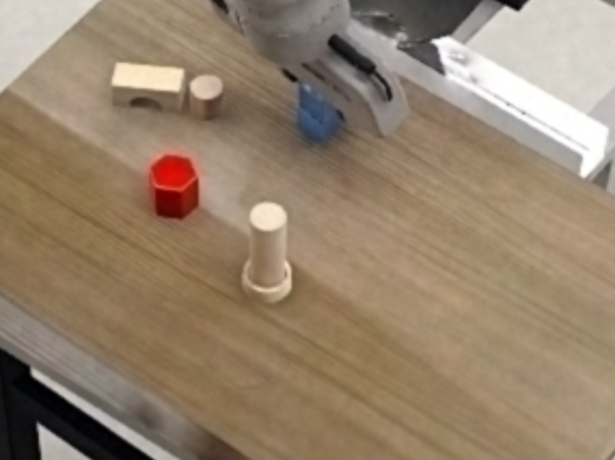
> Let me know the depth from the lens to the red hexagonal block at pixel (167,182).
1.99 metres
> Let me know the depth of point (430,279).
1.98 metres
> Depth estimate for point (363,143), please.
2.08 metres
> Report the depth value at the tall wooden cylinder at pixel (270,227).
1.90 metres
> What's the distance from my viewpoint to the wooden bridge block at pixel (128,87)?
2.07 metres
